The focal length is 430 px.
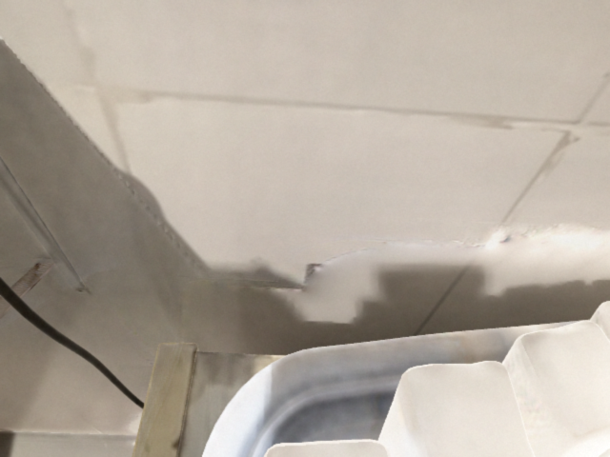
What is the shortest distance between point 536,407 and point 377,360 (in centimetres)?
6.6

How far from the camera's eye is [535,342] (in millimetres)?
170

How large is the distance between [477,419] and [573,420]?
38mm

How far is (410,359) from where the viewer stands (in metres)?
0.20

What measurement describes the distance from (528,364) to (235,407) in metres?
0.12

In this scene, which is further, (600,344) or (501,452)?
(600,344)

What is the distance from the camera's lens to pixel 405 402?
0.506 ft

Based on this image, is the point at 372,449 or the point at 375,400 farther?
the point at 375,400

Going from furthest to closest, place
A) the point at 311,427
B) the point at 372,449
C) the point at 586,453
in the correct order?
the point at 311,427 > the point at 586,453 > the point at 372,449

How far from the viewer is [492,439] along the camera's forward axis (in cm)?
14.5

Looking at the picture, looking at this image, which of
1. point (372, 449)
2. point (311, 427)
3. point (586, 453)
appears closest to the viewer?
point (372, 449)

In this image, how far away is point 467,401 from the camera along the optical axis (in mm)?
151

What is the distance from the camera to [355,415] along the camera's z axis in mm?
209

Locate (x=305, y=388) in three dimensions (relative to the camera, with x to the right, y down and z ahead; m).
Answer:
(0.000, 0.072, 0.195)

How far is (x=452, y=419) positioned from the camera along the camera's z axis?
0.15 m

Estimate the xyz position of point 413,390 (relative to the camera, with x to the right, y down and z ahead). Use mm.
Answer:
(38, 57, 153)

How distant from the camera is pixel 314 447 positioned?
0.14 meters

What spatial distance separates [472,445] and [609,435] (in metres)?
0.06

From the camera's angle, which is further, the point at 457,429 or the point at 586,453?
the point at 586,453

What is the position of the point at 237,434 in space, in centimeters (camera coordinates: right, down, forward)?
(-2.8, 8.5, 17.9)

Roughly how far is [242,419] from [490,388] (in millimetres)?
100

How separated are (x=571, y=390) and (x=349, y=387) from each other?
0.294ft

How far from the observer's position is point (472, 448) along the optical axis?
14.4 cm
